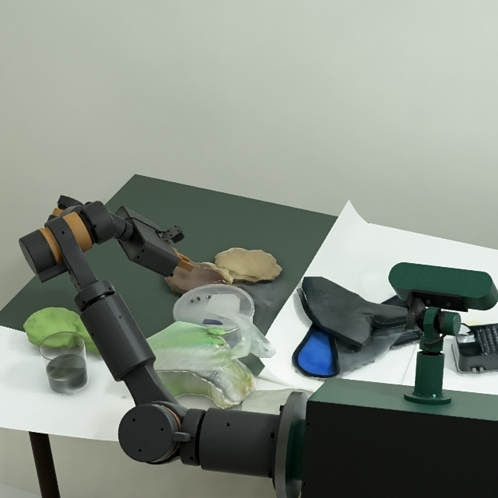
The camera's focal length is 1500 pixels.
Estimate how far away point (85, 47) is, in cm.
335.4
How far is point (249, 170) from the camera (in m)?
3.412
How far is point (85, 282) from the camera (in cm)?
235.1
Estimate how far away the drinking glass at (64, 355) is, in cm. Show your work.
True size ≈ 11.8 cm
Opposite edges: (57, 332), (75, 392)
Apparent size = √((75 − 57)² + (392 − 332)²) = 63 px
Depth = focal length × true size / apparent size = 1500 × 11.8 / 63 = 281.0 cm
